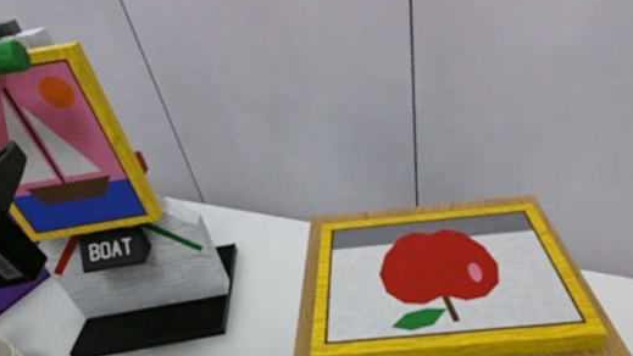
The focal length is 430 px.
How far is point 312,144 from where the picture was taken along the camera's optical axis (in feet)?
1.955

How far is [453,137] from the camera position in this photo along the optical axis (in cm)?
48.8

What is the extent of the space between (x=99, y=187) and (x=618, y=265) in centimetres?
57.2

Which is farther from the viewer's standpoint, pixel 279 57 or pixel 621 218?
pixel 279 57

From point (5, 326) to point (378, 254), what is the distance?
1.827 feet

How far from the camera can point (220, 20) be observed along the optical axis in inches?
22.37

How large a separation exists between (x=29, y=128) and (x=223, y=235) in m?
0.323

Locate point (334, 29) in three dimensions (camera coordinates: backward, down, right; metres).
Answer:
(-0.497, -0.157, 0.025)

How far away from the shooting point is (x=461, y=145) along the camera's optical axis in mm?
488

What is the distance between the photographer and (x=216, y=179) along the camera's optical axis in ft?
2.423

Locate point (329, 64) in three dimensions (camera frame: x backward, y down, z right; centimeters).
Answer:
(-52.1, -12.7, 2.1)

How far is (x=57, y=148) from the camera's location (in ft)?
1.358

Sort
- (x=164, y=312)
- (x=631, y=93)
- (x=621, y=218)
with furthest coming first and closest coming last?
1. (x=164, y=312)
2. (x=621, y=218)
3. (x=631, y=93)

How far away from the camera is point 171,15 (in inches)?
23.76

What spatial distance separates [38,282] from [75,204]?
0.298 metres

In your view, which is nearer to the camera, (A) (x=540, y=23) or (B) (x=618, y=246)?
(A) (x=540, y=23)

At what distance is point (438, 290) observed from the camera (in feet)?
0.867
